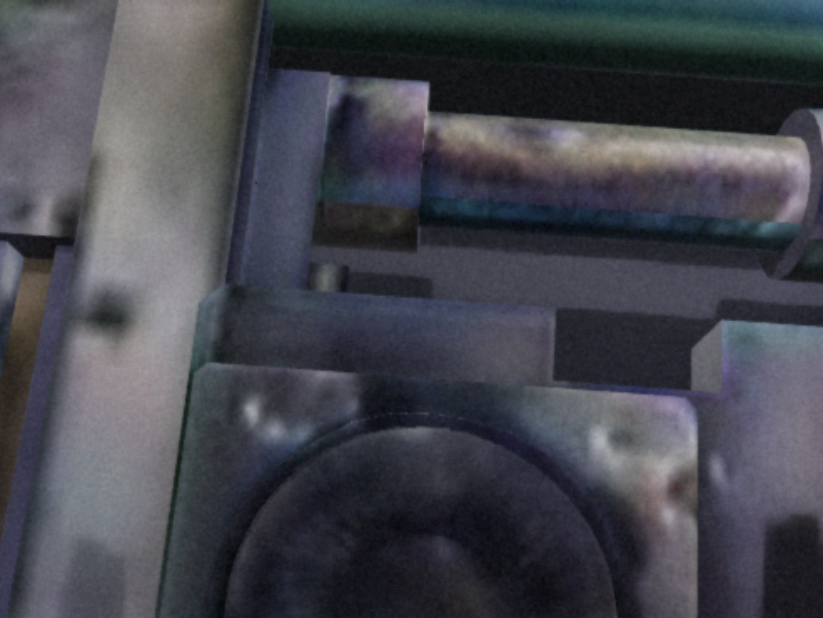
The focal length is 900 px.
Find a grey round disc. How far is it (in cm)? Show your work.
Pixel: (344, 595)
Endpoints: (223, 614), (617, 614)
Apparent span = 617 - 223 = 394 px
True span ≈ 4.5 cm
Distance = focal length × true span / apparent span = 900 × 4.5 / 394 = 10.3 cm
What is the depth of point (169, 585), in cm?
10.6
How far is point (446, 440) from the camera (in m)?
0.108
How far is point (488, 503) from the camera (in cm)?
10.5
